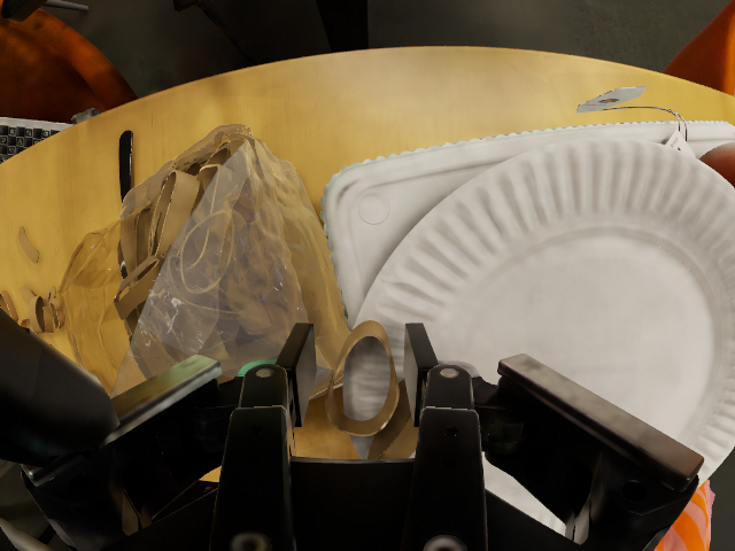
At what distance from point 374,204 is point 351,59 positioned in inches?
8.07

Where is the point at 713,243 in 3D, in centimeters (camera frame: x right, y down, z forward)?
(14.3, -1.3, 9.8)

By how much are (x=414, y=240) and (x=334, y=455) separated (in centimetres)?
31.8

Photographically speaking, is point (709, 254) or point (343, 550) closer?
point (343, 550)

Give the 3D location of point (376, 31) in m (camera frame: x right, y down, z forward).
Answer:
(0.025, -0.722, 0.891)

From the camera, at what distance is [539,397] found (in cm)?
7.5

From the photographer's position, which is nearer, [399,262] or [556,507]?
[556,507]

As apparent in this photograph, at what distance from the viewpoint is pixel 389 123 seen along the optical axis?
282 millimetres

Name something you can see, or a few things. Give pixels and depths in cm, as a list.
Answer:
- black spoon (126,180): 28.6 cm

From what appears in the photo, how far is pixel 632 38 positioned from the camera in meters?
0.842

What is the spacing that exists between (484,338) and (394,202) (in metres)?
0.069

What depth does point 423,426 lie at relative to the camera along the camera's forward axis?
2.49 inches

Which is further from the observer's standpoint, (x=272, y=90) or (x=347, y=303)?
(x=272, y=90)

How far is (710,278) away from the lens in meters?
0.105

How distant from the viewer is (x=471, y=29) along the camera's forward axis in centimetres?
88.0

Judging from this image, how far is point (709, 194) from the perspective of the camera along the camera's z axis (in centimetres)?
9.0

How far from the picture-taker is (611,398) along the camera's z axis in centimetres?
13.5

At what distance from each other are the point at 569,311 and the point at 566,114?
0.240 metres
